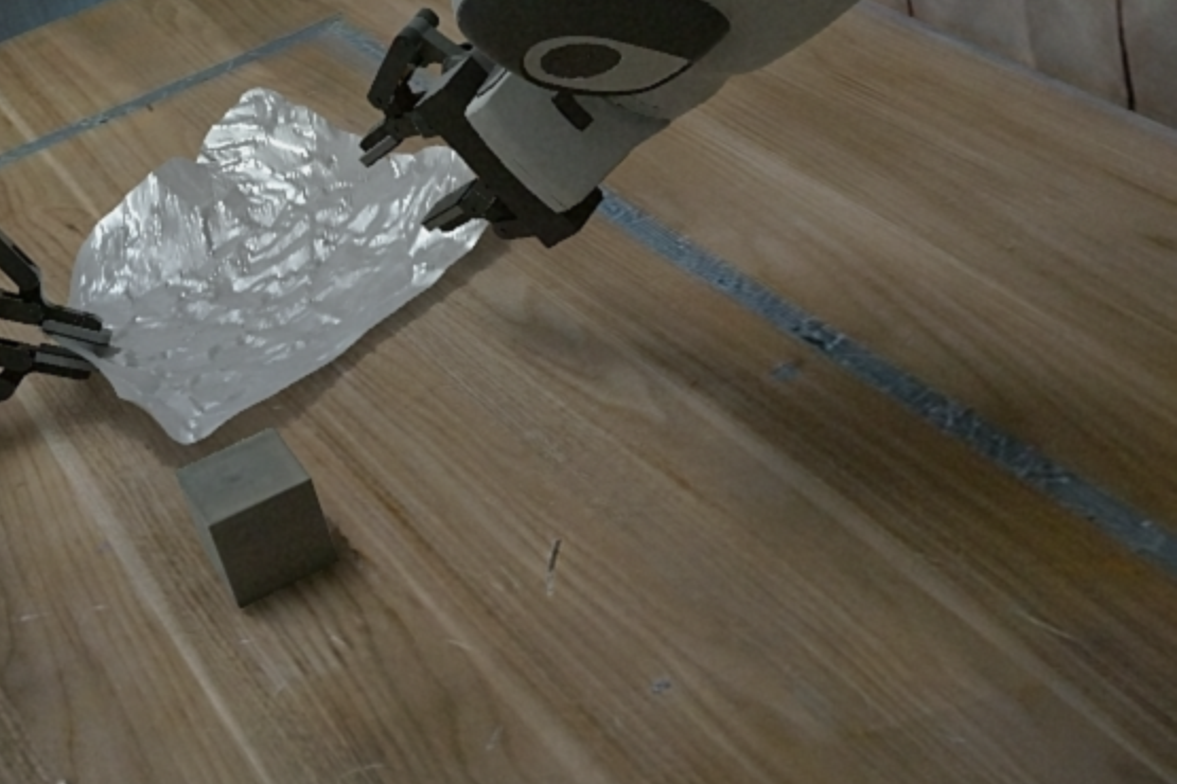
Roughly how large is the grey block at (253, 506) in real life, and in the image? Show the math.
Actual size ≈ 7.3 cm
Edges: (227, 447), (289, 584)
Size in pixels = √((289 - 227)² + (584 - 447)²) = 150 px
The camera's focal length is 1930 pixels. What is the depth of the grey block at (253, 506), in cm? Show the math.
Distance = focal length × actual size / size in pixels = 1930 × 7.3 / 150 = 93.9 cm
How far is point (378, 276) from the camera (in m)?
1.13
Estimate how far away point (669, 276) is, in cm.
108.2
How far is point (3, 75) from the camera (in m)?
1.53
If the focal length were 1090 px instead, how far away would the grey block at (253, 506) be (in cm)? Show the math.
Distance = focal length × actual size / size in pixels = 1090 × 7.3 / 150 = 53.0 cm
